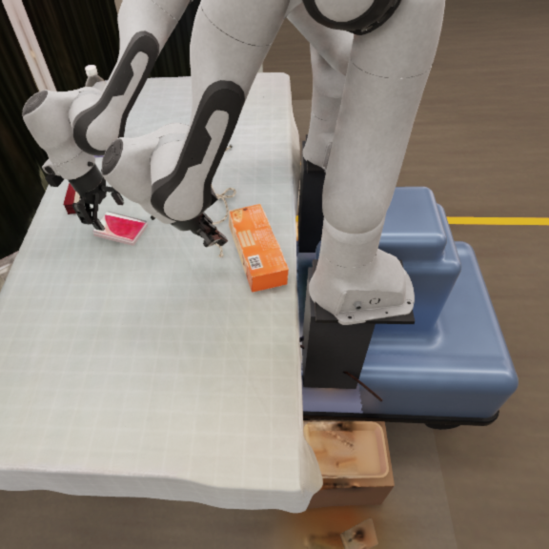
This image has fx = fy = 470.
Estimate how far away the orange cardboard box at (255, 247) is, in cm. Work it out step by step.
Actual size ≈ 9.8 cm
Endpoints: (238, 254), (277, 240)
Apparent size = √((277 - 238)² + (254 - 240)²) = 41 px
Depth = focal length · actual size / apparent size = 470 · 9.8 / 41 = 112.3 cm
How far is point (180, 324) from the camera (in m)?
1.04
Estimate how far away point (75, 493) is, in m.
0.96
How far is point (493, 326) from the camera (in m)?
1.37
